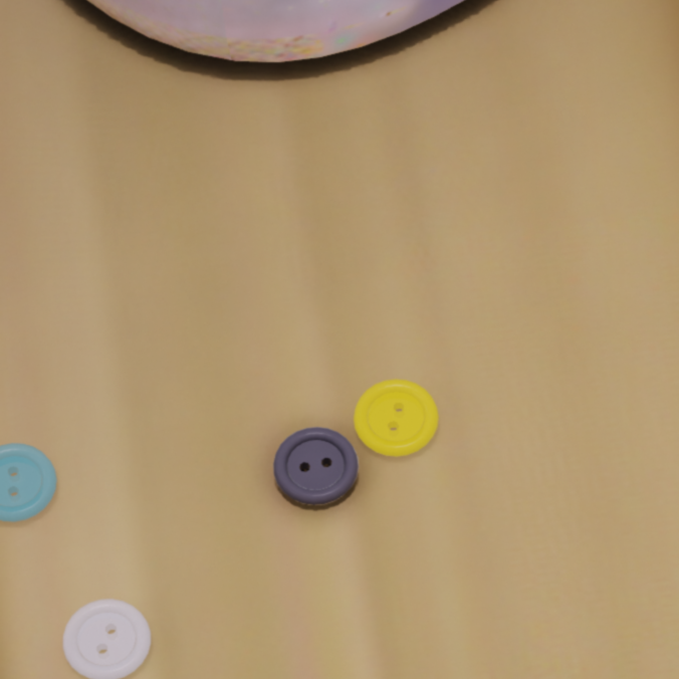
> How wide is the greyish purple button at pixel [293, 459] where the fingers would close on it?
0.011 m
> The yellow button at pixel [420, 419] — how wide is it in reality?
0.011 m
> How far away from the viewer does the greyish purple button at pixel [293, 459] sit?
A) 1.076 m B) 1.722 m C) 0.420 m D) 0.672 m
C) 0.420 m
